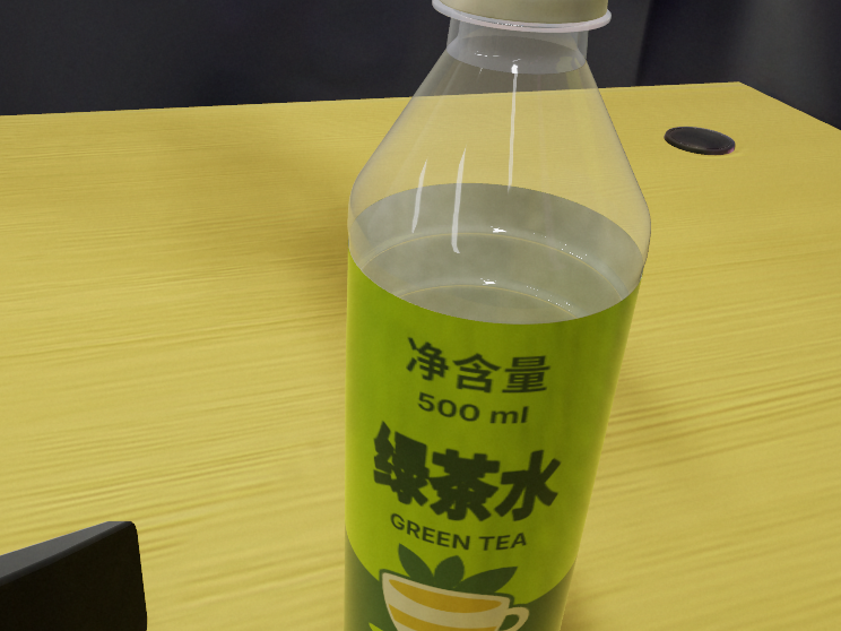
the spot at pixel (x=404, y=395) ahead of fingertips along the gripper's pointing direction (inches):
3
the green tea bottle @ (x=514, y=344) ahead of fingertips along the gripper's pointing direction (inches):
3
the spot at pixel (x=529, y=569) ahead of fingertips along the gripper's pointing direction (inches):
3
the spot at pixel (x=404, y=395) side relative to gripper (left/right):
left
